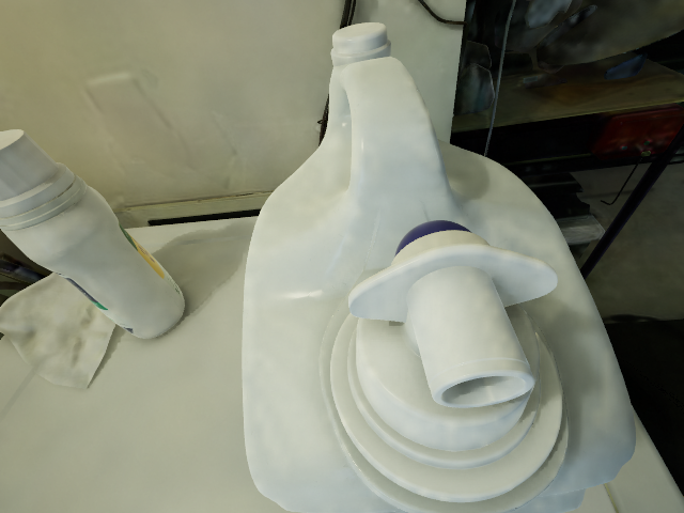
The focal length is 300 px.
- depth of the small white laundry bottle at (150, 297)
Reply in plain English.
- The small white laundry bottle at (150, 297) has a depth from the camera of 13.1in.
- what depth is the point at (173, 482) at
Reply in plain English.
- The camera sees the point at (173, 482) at a depth of 10.3in.
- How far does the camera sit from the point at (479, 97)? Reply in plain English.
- Relative to the camera, the point at (479, 97) sits at a depth of 28.6in.
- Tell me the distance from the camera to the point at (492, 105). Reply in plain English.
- In camera coordinates, the point at (492, 105) has a depth of 30.2in.
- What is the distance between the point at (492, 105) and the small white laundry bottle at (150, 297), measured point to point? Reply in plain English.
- Going straight from the point at (492, 105) to the small white laundry bottle at (150, 297) covers 33.3in.
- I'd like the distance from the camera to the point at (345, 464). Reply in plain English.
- In camera coordinates, the point at (345, 464) has a depth of 3.6in.
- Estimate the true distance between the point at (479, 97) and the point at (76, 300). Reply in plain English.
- The real-world distance between the point at (479, 97) and the point at (76, 300) is approximately 34.1in.
